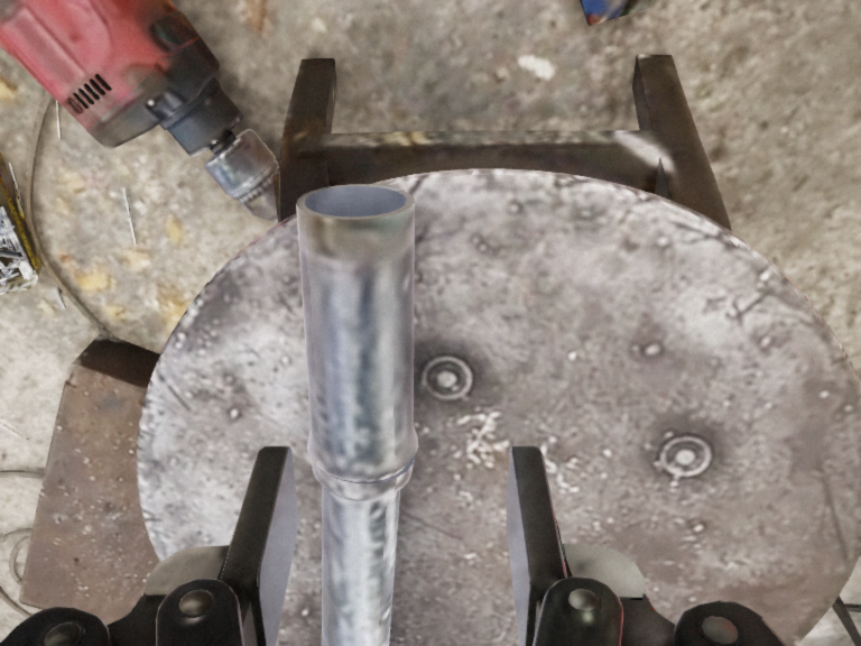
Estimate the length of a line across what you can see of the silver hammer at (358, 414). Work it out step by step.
True size ≈ 2.8 cm
Edge pixels: (309, 415), (413, 414)
Apparent size = √((413 - 309)² + (415 - 414)²) = 104 px
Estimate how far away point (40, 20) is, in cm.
39.9
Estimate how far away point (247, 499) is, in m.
0.14
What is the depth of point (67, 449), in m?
0.55
